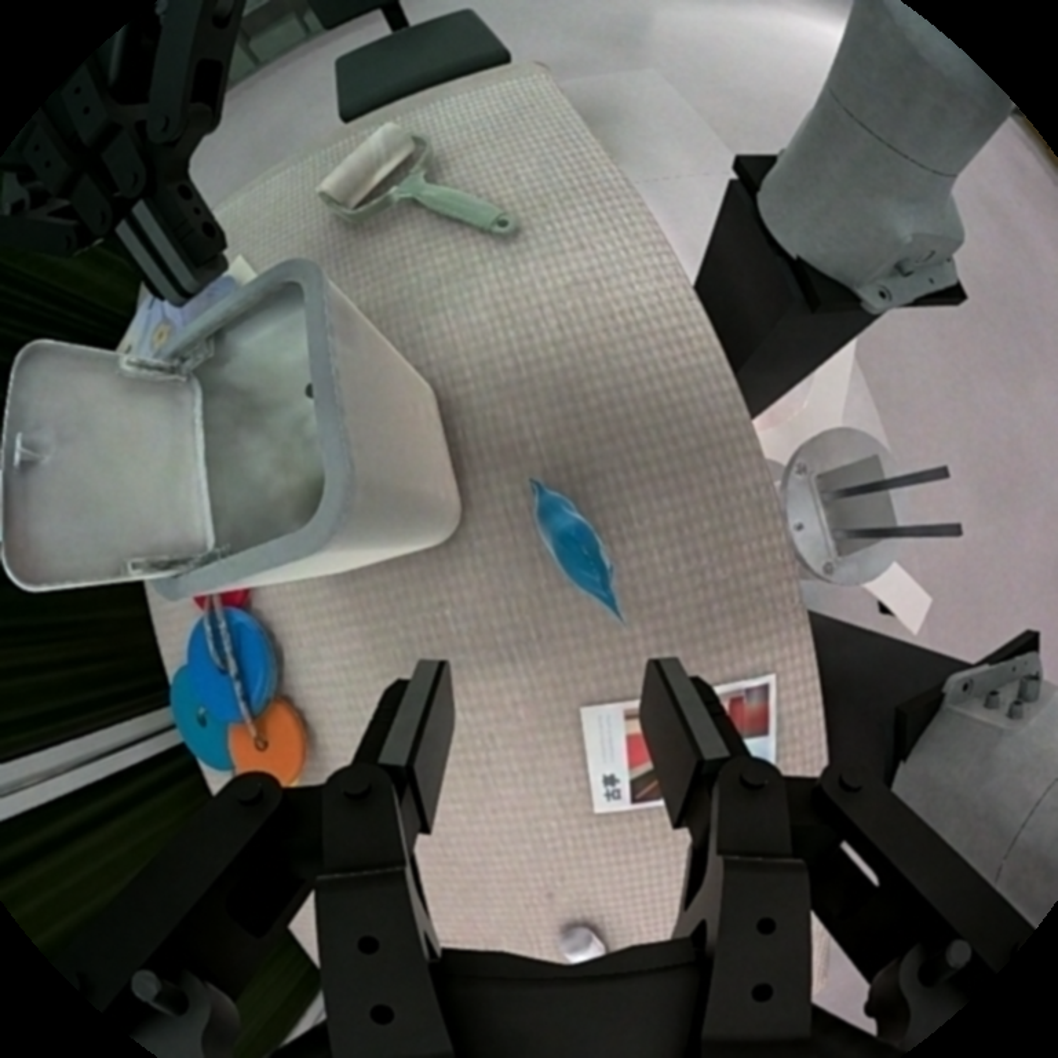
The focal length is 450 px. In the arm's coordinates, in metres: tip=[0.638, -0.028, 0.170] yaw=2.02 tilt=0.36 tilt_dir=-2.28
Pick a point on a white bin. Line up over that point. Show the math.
White bin: at (171, 495)
Where the gripper would land: (578, 597)
Offset right in the picture ≈ -0.193 m
Offset up in the picture ≈ 0.060 m
Picture right, in the arm's axes = (cos(yaw), sin(yaw)) = (cos(2.02), sin(2.02)) = (-0.434, 0.901)
Picture up, in the arm's axes = (-sin(yaw), cos(yaw)) = (-0.901, -0.434)
Move = offset right × picture right + offset up × picture up = -0.193 × (-0.434, 0.901) + 0.060 × (-0.901, -0.434) = (0.030, -0.200) m
New position = tip + move = (0.638, -0.028) + (0.030, -0.200) = (0.668, -0.228) m
Length of the move = √(0.030² + (-0.200)²) = 0.202 m
Lined up to begin with (within 0.02 m)? 0.202 ≥ 0.02, so no
